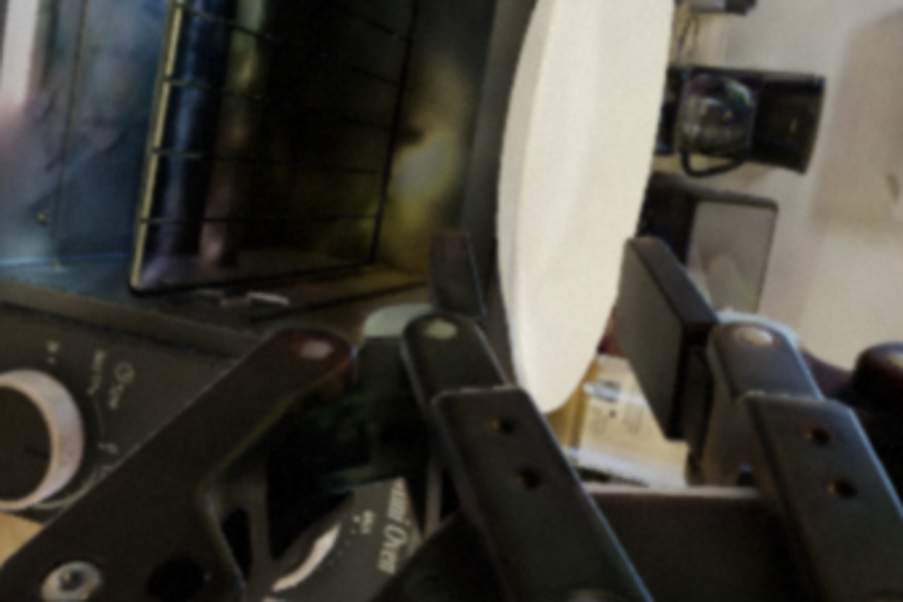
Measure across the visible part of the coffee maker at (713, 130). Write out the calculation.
True size ≈ 20.2 cm
Opposite edges: (706, 178), (723, 77)
Size in the image = √((723 - 706)² + (178 - 77)²) = 102 px
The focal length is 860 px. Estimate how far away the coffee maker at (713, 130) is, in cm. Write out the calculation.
Depth = focal length · true size / size in the image = 860 · 20.2 / 102 = 170.3 cm
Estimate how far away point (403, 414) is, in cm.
12.2
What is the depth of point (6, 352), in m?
0.29
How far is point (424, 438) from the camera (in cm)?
12.5
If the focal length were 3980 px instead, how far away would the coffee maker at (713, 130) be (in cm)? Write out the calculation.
Depth = focal length · true size / size in the image = 3980 · 20.2 / 102 = 788.2 cm
